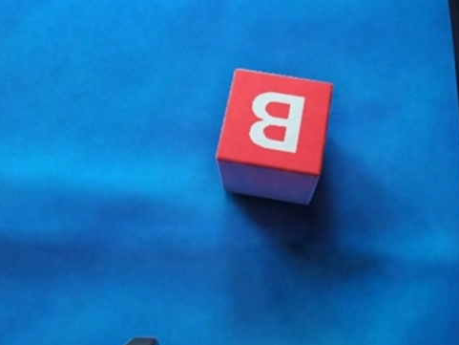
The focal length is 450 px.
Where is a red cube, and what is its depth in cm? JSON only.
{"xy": [265, 128], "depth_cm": 12.9}
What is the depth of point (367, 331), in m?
0.142
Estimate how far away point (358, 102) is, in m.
0.165
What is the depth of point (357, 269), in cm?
14.7
